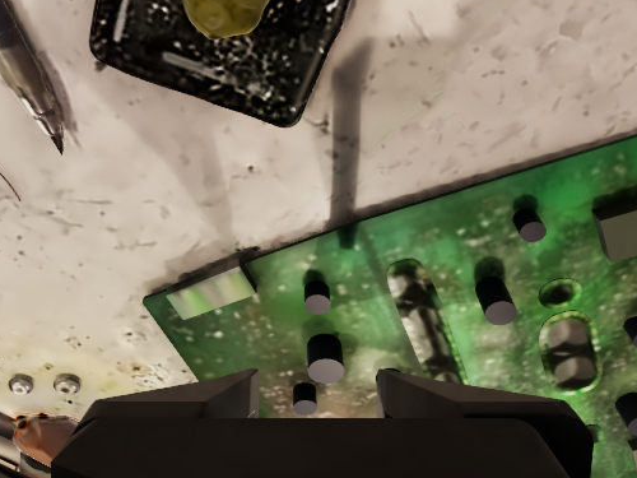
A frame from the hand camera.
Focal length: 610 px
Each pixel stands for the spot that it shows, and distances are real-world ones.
> Any idea how far the spot at pixel (55, 149) is from the spot at pixel (510, 305)?
about 14.1 centimetres
> How far off is the spot at pixel (432, 115) from the spot at pixel (580, 57)?
about 4.0 centimetres
> Camera distance of the spot at pixel (580, 57)?
about 15.9 centimetres
> Looking at this photo, what's the depth of the spot at pixel (573, 161)?
about 17.4 centimetres
> For the log: distance between the spot at pixel (314, 87) and the spot at pixel (573, 161)?
about 7.7 centimetres
> Which is nearest the camera out of the spot at pixel (314, 87) and the spot at pixel (510, 305)?
the spot at pixel (314, 87)
> camera to the spot at pixel (55, 149) distance pls
about 16.9 centimetres
> The spot at pixel (266, 27) is how far from the camera?
about 14.7 centimetres
